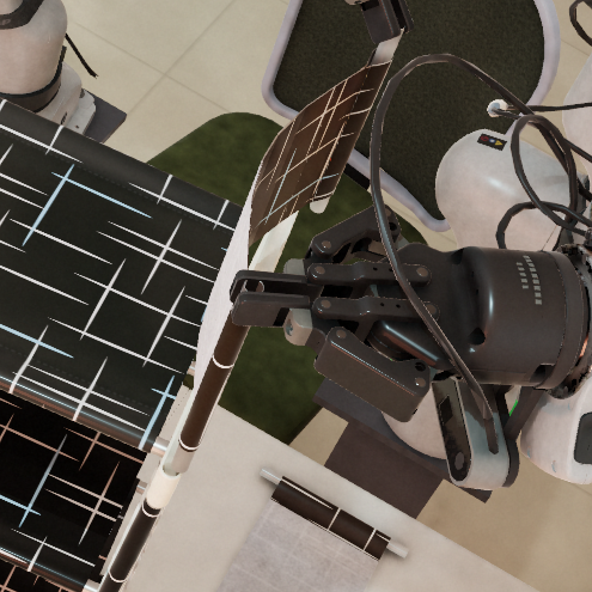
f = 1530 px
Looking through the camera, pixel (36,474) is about 113 cm away.
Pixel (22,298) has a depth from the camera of 99 cm.
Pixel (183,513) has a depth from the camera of 160 cm.
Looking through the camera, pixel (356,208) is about 236 cm away.
